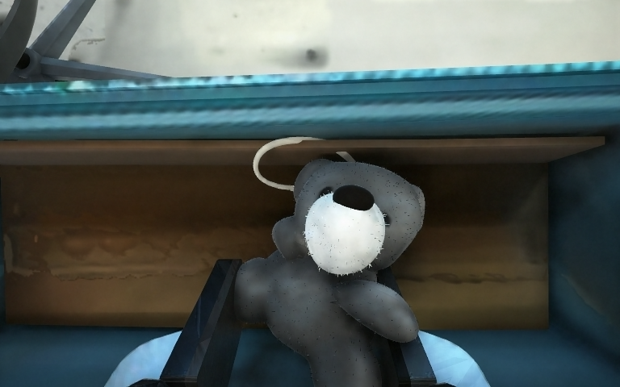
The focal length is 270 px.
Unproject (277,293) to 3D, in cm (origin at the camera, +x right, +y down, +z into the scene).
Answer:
(-0.9, 2.7, 7.1)

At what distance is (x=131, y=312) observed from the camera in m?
0.12

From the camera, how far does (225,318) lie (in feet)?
0.22

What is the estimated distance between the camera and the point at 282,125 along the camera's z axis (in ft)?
0.26

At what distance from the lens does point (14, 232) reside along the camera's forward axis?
118mm

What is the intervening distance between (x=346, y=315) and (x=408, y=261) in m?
0.06

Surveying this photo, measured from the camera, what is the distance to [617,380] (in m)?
0.08

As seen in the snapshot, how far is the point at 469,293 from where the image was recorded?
0.11m

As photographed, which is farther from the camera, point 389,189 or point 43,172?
point 43,172

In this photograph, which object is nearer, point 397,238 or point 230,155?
point 397,238

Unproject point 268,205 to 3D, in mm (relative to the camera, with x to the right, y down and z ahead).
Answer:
(-18, 5, 114)

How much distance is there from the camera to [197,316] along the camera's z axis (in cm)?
6.3

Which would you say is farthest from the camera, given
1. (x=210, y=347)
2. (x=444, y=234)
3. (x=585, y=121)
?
(x=444, y=234)

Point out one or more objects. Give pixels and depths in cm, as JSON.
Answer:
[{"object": "grey plush toy", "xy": [320, 270], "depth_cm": 7.0}]

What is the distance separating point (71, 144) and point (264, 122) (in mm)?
69

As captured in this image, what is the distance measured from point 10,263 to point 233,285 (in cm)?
11.9

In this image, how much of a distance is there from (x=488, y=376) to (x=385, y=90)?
97mm

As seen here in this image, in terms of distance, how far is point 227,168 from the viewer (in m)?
0.11
